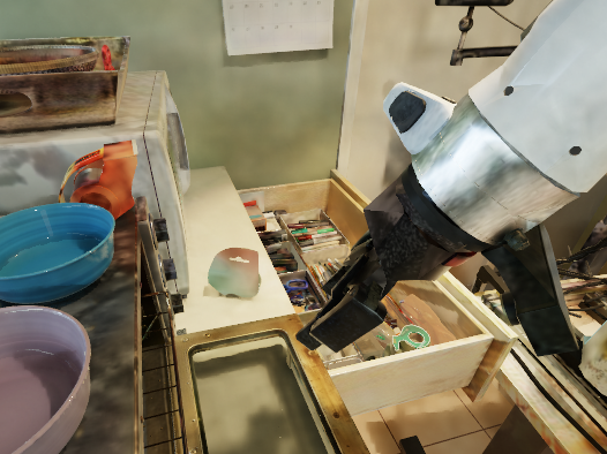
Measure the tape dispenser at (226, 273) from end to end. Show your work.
Physical size ≈ 9.4 cm
Endpoints: (208, 273), (259, 273)
Apparent size = 259 - 208 = 51 px
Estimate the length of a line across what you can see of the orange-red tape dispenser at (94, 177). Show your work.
Physical size ≈ 6.5 cm
Endpoints: (64, 176), (132, 180)
Apparent size = √((132 - 64)² + (180 - 176)²) = 68 px
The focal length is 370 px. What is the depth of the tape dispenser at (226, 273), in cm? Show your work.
Distance = focal length × physical size / apparent size = 370 × 9.4 / 51 = 68.2 cm
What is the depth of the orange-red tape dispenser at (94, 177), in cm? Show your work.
Distance = focal length × physical size / apparent size = 370 × 6.5 / 68 = 35.4 cm
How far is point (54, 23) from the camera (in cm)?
87.6
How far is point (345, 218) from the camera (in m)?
1.19
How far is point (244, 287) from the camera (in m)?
0.66
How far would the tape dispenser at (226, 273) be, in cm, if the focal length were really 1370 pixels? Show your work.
Distance = focal length × physical size / apparent size = 1370 × 9.4 / 51 = 252.5 cm
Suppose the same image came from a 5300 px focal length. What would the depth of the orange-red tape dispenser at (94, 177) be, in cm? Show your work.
Distance = focal length × physical size / apparent size = 5300 × 6.5 / 68 = 506.6 cm
